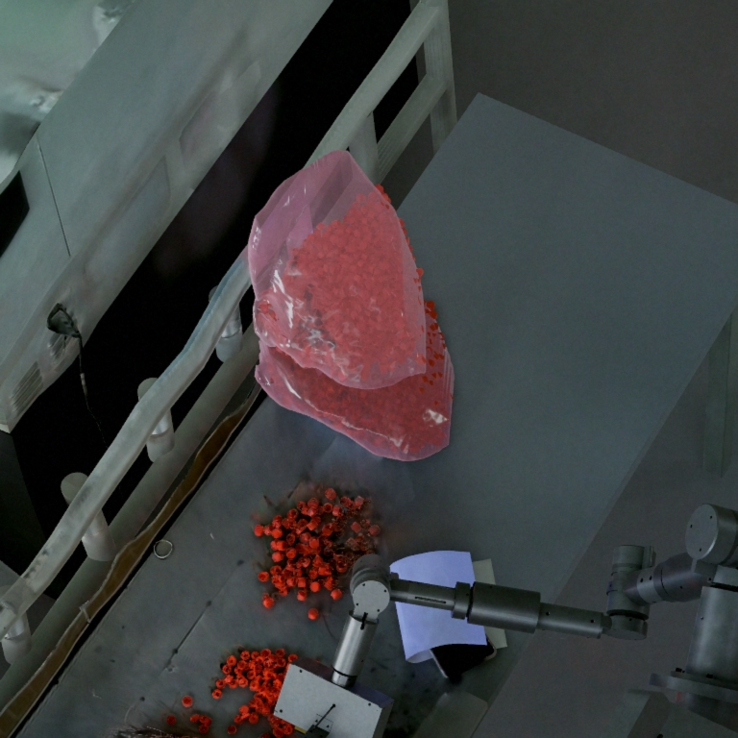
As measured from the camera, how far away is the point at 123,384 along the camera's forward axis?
16.597 feet

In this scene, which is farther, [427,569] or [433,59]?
[433,59]

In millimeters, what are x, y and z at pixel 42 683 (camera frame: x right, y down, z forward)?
(-480, 463, 4359)

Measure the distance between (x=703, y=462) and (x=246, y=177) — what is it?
96.5 centimetres

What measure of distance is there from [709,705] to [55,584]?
5.822 feet

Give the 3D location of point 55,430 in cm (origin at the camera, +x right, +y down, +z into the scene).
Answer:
(-51.9, 10.1, 490.2)

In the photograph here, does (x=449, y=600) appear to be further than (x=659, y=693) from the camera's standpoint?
Yes

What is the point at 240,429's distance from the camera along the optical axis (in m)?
4.59

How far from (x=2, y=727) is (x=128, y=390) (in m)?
0.92

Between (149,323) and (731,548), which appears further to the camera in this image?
(149,323)

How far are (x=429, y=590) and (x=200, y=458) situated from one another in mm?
576

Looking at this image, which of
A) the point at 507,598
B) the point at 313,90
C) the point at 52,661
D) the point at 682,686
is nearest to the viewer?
the point at 682,686

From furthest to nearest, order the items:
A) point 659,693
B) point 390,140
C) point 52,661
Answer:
1. point 390,140
2. point 52,661
3. point 659,693

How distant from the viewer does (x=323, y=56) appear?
5248mm

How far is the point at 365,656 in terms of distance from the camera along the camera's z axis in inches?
160.83

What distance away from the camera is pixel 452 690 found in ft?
14.19

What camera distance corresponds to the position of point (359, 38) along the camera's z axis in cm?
536.1

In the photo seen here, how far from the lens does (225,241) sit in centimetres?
520.4

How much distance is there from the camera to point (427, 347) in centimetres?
457.9

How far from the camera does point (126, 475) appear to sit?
17.198ft

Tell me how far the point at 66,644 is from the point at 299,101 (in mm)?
1279

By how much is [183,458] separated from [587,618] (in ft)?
2.72

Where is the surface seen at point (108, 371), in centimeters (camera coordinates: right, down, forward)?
(-43.9, 0.4, 498.1)
